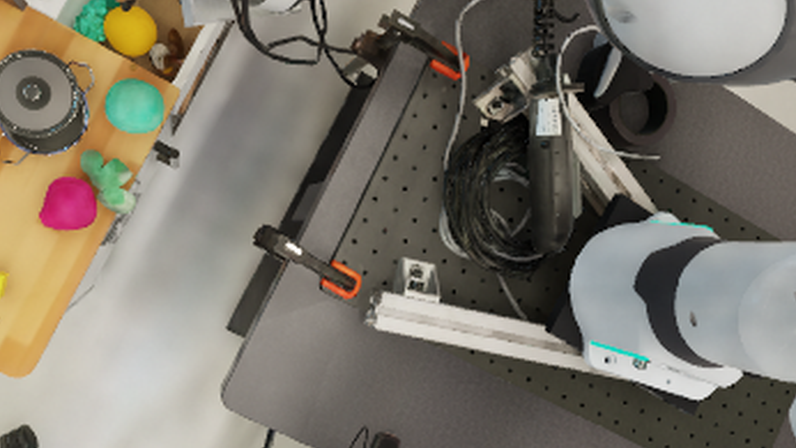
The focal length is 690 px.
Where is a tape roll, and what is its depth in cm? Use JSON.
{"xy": [624, 136], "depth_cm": 77.6}
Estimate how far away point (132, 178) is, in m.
0.832
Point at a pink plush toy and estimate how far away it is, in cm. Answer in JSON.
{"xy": [67, 207], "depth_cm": 77.5}
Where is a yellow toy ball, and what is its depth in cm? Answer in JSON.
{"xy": [134, 28], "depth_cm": 86.5}
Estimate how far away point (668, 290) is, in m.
0.610
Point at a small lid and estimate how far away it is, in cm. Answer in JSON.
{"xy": [44, 90], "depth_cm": 77.5}
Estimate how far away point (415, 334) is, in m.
0.710
